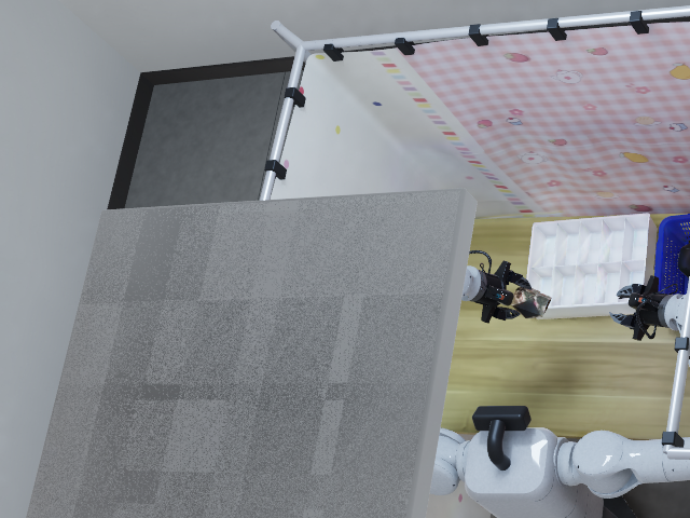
### Find the distance between the surface at (156, 221) and the camera.
A: 2.82 m
B: 1.33 m
C: 0.30 m
D: 0.63 m
A: 2.82 m

### Where along the depth axis is the surface at (495, 95), counting from the camera?
A: 2.21 m
B: 4.35 m
B: 4.35 m

### What's the distance to the surface at (432, 171) from the camera position?
A: 2.78 m
B: 4.79 m
C: 8.26 m
B: 4.79 m

